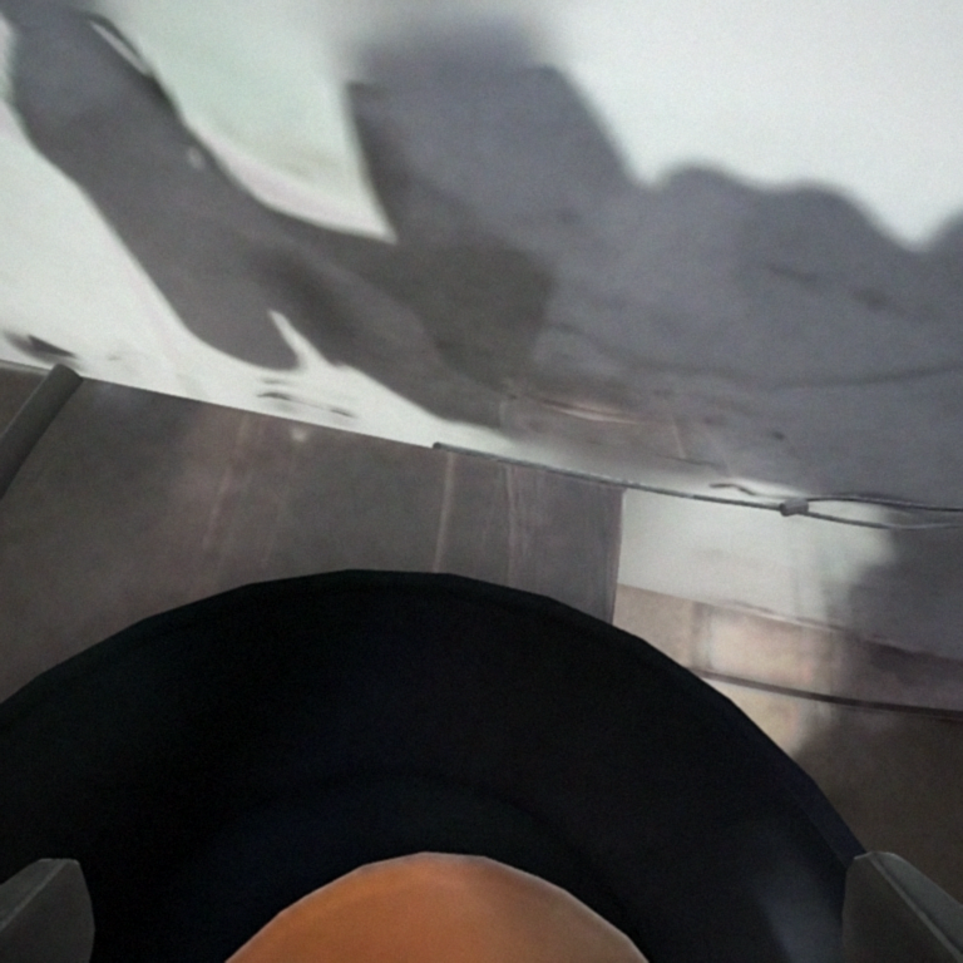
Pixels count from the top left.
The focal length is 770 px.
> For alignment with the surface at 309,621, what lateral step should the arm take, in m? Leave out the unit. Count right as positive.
-0.030
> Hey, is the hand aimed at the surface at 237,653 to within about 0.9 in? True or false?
False.
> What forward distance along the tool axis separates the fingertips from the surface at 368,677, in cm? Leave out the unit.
5.9
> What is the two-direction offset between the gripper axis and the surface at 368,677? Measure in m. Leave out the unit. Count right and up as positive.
[-0.021, -0.014]
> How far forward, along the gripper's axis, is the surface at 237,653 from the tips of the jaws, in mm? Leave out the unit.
53
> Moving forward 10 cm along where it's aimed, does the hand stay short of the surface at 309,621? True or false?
False.
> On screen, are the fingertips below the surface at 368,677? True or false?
True.
